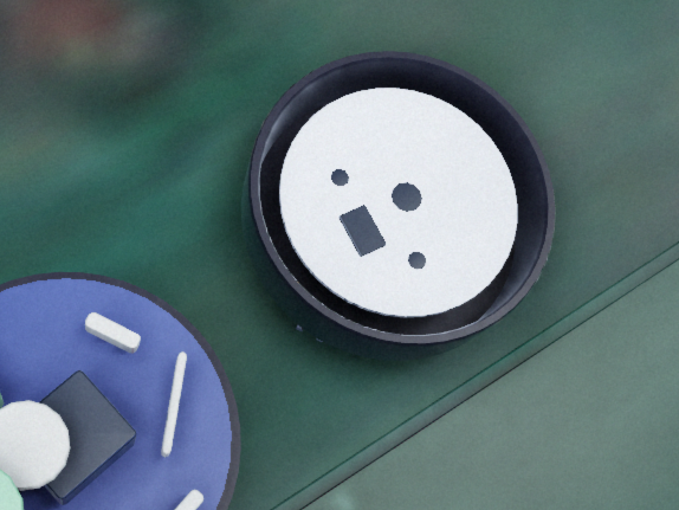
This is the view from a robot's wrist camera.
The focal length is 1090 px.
1. Which sits in front relative to the camera, the point at column 608, row 109 or the point at column 299, row 239?
The point at column 299, row 239
2. From the point at column 299, row 239, how far is the point at column 523, row 309? Answer in cm.
Approximately 5.8 cm
3. does the point at column 584, row 150 sit further than 40 cm away from the lens
No
4. For this image, determine the depth of the point at column 523, row 309. Answer in cm.
Approximately 25.3 cm
